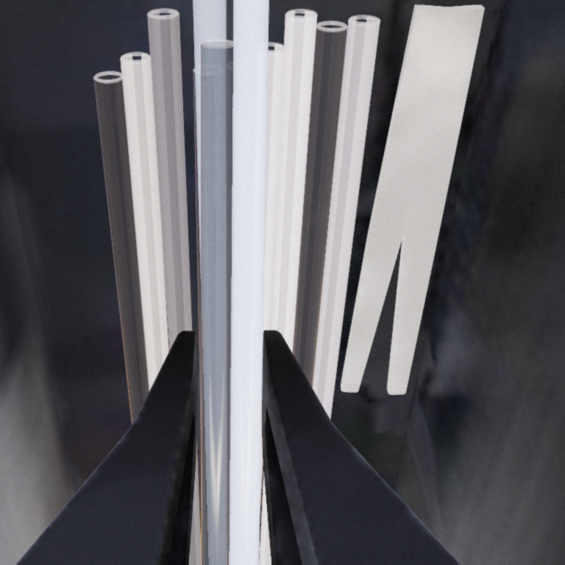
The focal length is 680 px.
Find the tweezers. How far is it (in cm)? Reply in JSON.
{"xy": [437, 37], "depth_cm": 12.9}
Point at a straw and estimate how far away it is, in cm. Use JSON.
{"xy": [242, 215], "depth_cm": 12.3}
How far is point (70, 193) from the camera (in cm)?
15.7
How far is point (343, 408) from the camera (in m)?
0.196
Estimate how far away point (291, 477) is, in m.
0.094
